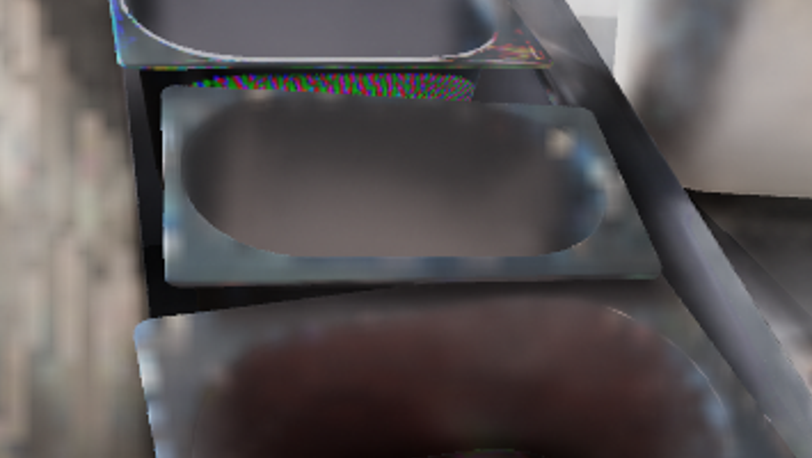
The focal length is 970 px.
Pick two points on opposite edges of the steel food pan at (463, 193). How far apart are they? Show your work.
Physical span ≈ 16.1 cm
Opposite edges: (162, 198), (631, 198)
Span in the image = 631 - 162 = 469 px
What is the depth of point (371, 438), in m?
0.335
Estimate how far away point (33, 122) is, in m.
0.338
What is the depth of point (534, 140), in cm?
37.7
